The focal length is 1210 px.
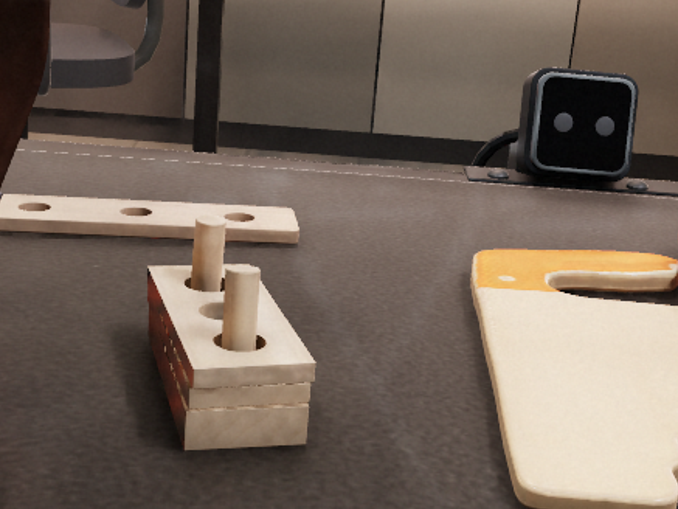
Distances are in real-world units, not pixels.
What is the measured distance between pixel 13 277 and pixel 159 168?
0.480 ft

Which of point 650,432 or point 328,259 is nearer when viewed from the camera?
point 650,432

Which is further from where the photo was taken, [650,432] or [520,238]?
[520,238]

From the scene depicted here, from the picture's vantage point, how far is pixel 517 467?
26.8 centimetres

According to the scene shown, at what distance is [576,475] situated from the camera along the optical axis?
10.47 inches

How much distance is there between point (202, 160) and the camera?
53.4 cm

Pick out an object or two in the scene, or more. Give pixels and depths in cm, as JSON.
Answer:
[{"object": "small block", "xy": [228, 435], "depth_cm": 27.7}, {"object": "toy saw", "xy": [568, 450], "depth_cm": 27.7}, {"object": "light wooden plank", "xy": [112, 222], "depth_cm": 41.6}]

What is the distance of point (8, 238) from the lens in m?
0.41

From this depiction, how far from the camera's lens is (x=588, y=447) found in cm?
27.9

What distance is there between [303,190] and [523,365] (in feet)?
0.64

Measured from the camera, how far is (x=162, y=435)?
283mm

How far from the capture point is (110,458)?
0.886 feet

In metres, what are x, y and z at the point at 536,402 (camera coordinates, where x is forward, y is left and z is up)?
(0.300, -0.049, -0.037)

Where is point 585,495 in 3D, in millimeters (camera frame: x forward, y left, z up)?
(259, -53, -52)

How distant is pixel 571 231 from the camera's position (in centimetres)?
47.1

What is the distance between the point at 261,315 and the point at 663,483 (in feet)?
0.34

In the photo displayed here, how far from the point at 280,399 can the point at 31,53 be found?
0.310 feet

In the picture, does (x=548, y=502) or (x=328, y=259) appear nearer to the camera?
(x=548, y=502)
